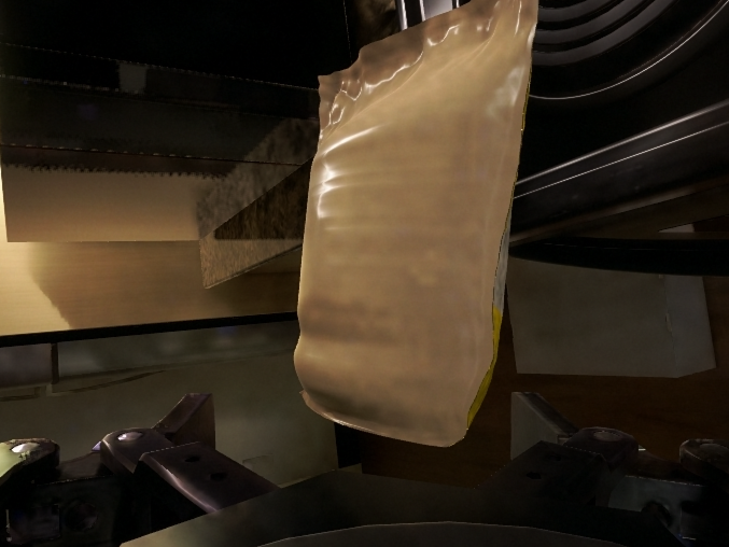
| the bag at (x=411, y=353) z distance from camera | 31 cm |
| straight-line distance the bag at (x=411, y=353) to point (x=164, y=155) | 43 cm |
| sensor-to-point (x=521, y=29) distance | 30 cm |
| range to point (x=598, y=407) | 134 cm |
| deeper of point (x=674, y=176) and point (x=164, y=155) | Point (x=164, y=155) |
| front-most of point (x=709, y=366), point (x=321, y=85) | Point (x=321, y=85) |
| range to point (x=599, y=291) | 117 cm |
| point (x=521, y=29) / point (x=674, y=176) distance | 11 cm |
